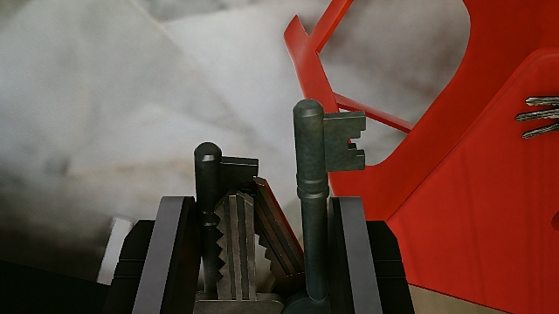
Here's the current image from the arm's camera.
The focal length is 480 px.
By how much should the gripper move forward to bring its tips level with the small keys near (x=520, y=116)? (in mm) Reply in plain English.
In the gripper's forward direction, the gap from the tips to the small keys near (x=520, y=116) measures 188 mm.
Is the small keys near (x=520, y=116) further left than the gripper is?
no
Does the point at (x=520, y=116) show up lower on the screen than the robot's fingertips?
No.
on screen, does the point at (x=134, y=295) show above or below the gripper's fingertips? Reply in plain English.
In the image, the point at (x=134, y=295) is below the gripper's fingertips.
